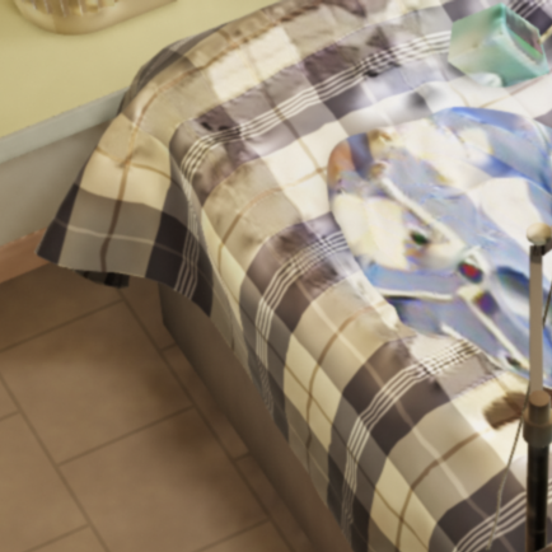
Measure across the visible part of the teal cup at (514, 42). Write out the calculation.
Real size ≈ 12.6 cm
Edge pixels: (513, 11), (516, 83)
Size in the image = √((516 - 513)² + (83 - 11)²) = 72 px
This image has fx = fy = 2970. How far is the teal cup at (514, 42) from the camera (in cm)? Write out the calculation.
Depth = focal length × real size / size in the image = 2970 × 12.6 / 72 = 519.8 cm
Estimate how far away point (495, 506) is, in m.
4.633
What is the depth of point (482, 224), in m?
4.951
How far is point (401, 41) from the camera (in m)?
5.236
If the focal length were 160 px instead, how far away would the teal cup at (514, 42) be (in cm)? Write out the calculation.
Depth = focal length × real size / size in the image = 160 × 12.6 / 72 = 28.0 cm
